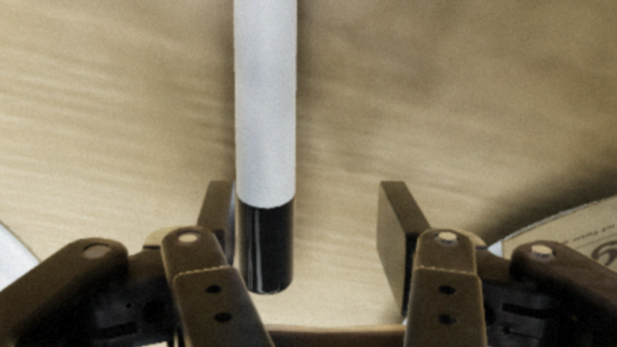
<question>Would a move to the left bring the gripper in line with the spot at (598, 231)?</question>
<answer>no</answer>
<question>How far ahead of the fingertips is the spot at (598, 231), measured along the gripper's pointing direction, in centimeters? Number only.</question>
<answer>1.6</answer>
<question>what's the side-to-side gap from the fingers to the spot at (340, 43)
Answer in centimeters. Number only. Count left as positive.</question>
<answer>-1.0</answer>
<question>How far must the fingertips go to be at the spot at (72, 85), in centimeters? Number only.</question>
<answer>7.8</answer>
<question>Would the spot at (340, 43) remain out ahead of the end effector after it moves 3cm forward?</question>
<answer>no</answer>
